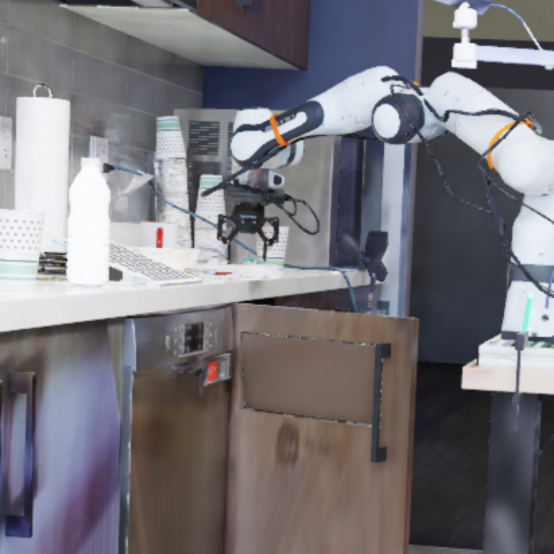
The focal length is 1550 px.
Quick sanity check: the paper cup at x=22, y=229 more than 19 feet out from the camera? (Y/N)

N

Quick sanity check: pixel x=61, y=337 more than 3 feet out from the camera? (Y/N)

Y

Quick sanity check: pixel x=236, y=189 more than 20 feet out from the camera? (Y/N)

N

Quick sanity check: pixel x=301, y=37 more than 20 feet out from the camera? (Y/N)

N

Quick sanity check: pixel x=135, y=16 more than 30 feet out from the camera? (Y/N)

N

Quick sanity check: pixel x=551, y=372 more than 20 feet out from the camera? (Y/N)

N

